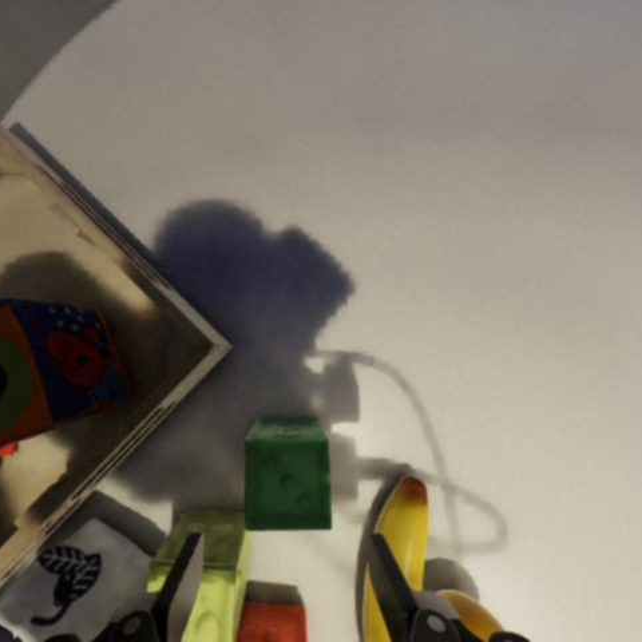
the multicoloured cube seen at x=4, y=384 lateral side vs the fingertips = left
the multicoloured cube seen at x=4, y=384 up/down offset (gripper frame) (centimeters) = up 7.5
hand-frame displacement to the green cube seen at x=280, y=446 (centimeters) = left 0.4 / up 3.2 / forward 3.2
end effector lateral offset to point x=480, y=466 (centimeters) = right 15.9
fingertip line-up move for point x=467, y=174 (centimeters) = right 16.9 / up 25.4
